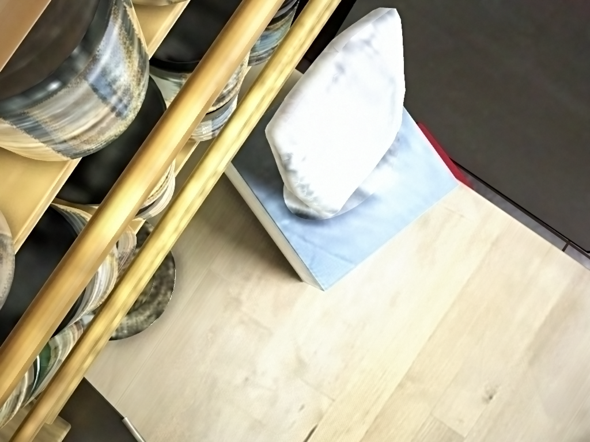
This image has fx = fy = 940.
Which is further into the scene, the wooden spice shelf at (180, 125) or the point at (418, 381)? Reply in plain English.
The point at (418, 381), it's more distant.
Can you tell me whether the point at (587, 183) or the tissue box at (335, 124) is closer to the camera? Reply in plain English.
the tissue box at (335, 124)
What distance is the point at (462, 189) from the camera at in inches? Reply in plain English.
Depth: 28.6 in.
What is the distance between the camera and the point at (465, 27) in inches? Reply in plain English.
It's 41.2 in away.
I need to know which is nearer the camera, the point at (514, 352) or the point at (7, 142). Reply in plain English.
Pretty sure it's the point at (7, 142).
